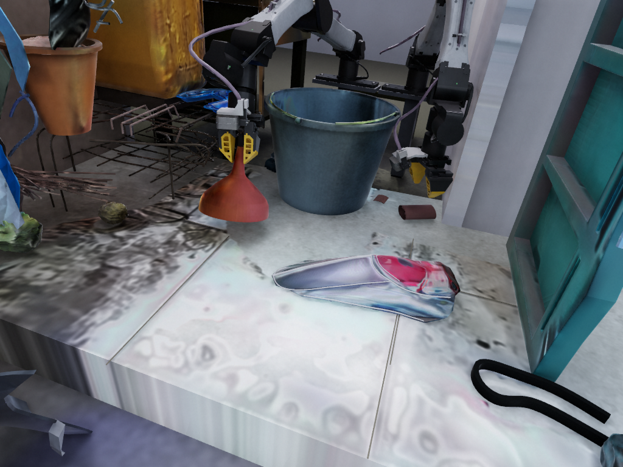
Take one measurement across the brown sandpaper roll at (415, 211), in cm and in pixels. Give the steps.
Actual span ~ 9.5 cm
Edges: (398, 212), (435, 211)
Apparent span = sqrt((435 - 398)**2 + (212 - 211)**2) = 37 px
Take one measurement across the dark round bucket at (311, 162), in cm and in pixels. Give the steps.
Actual span ~ 27.3 cm
Edges: (273, 151), (384, 151)
Apparent span = 384 - 273 = 111 px
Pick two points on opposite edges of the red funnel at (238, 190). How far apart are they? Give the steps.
Actual span ~ 12.4 cm
Edges: (222, 179), (268, 213)
Apparent span = sqrt((268 - 222)**2 + (213 - 179)**2) = 57 px
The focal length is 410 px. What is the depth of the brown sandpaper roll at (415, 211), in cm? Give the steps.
Depth = focal length * actual span / apparent span = 410 * 9.5 / 37 = 105.3 cm
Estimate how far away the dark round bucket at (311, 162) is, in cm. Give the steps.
Depth = focal length * actual span / apparent span = 410 * 27.3 / 111 = 100.8 cm
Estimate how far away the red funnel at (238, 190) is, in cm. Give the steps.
Depth = focal length * actual span / apparent span = 410 * 12.4 / 57 = 89.2 cm
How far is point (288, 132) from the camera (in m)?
0.94
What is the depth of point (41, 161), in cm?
90.8
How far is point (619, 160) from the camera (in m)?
0.53
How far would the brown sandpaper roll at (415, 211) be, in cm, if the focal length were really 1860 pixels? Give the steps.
Depth = focal length * actual span / apparent span = 1860 * 9.5 / 37 = 477.6 cm
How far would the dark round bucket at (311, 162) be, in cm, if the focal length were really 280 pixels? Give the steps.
Depth = focal length * actual span / apparent span = 280 * 27.3 / 111 = 68.9 cm
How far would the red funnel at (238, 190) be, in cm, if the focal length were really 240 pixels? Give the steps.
Depth = focal length * actual span / apparent span = 240 * 12.4 / 57 = 52.2 cm
